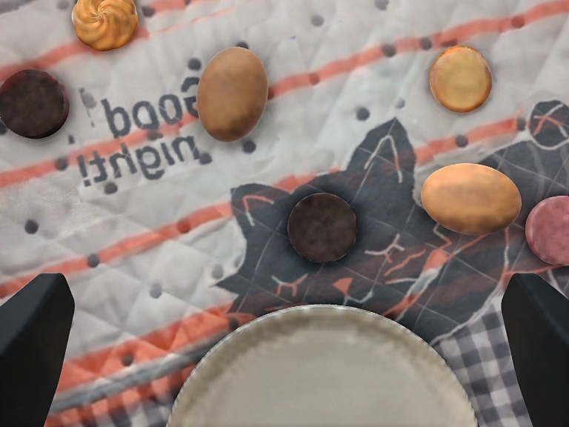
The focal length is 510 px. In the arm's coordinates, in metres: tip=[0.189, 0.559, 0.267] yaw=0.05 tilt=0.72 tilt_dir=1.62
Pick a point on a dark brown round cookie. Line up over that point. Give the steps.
Dark brown round cookie: pixel (310, 223)
Where the gripper would land: (288, 246)
Offset right in the image ≈ 0.015 m
Offset up in the image ≈ 0.015 m
Image right, in the arm's axes = (cos(yaw), sin(yaw)) = (cos(0.05), sin(0.05)) = (0.999, 0.050)
Image up, in the arm's axes = (-sin(yaw), cos(yaw)) = (-0.050, 0.999)
Move = offset right × image right + offset up × image up = 0.015 × (0.999, 0.050) + 0.015 × (-0.050, 0.999) = (0.014, 0.016) m
Target = tip + move = (0.189, 0.559) + (0.014, 0.016) = (0.203, 0.575) m
Length of the move = √(0.014² + 0.016²) = 0.021 m
Lined up before moving (within 0.02 m)? 0.021 ≥ 0.02, so no
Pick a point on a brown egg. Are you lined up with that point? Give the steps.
Brown egg: pixel (229, 113)
Where the gripper would land: (288, 246)
Offset right in the image ≈ -0.034 m
Offset up in the image ≈ 0.080 m
Image right, in the arm's axes = (cos(yaw), sin(yaw)) = (cos(0.05), sin(0.05)) = (0.999, 0.050)
Image up, in the arm's axes = (-sin(yaw), cos(yaw)) = (-0.050, 0.999)
Move = offset right × image right + offset up × image up = -0.034 × (0.999, 0.050) + 0.080 × (-0.050, 0.999) = (-0.038, 0.078) m
Target = tip + move = (0.189, 0.559) + (-0.038, 0.078) = (0.151, 0.637) m
Length of the move = √((-0.038)² + 0.078²) = 0.087 m
Lined up (within 0.02 m)? 0.087 ≥ 0.02, so no
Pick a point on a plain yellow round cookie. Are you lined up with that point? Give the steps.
Plain yellow round cookie: pixel (452, 83)
Where the gripper would land: (288, 246)
Offset right in the image ≈ 0.107 m
Offset up in the image ≈ 0.106 m
Image right, in the arm's axes = (cos(yaw), sin(yaw)) = (cos(0.05), sin(0.05)) = (0.999, 0.050)
Image up, in the arm's axes = (-sin(yaw), cos(yaw)) = (-0.050, 0.999)
Move = offset right × image right + offset up × image up = 0.107 × (0.999, 0.050) + 0.106 × (-0.050, 0.999) = (0.102, 0.111) m
Target = tip + move = (0.189, 0.559) + (0.102, 0.111) = (0.291, 0.670) m
Length of the move = √(0.102² + 0.111²) = 0.151 m
Lined up (within 0.02 m)? 0.151 ≥ 0.02, so no
